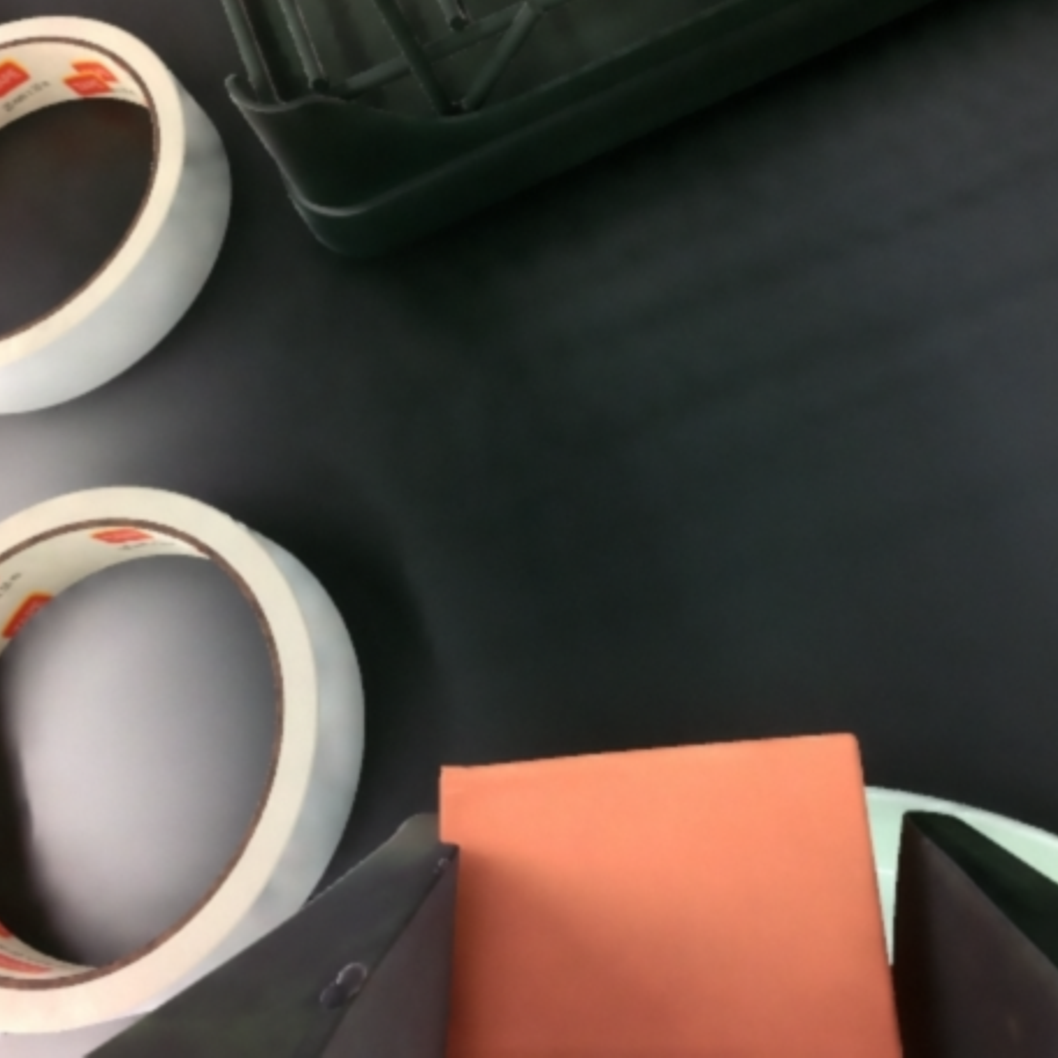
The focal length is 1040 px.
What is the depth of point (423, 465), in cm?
20.4
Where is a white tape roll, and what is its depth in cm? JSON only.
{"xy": [267, 871], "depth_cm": 16.4}
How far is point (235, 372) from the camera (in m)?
0.219
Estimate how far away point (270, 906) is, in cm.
16.9
